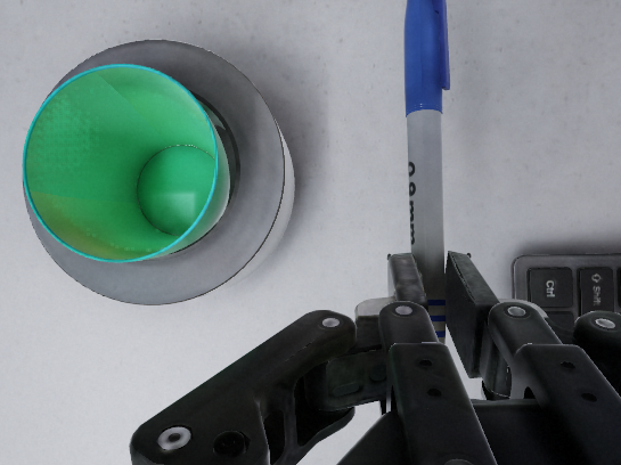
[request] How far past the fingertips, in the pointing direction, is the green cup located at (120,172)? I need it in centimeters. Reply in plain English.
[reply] Depth-wise, along the approach, the green cup located at (120,172) lies in front of the fingers by 9.5 centimeters.
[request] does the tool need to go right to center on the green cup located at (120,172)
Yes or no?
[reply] no
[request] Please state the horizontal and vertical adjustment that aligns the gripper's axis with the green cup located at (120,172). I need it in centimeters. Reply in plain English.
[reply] In gripper coordinates, pointing the fingers straight at the green cup located at (120,172) calls for a shift of 14.1 centimeters left and 1.5 centimeters up.
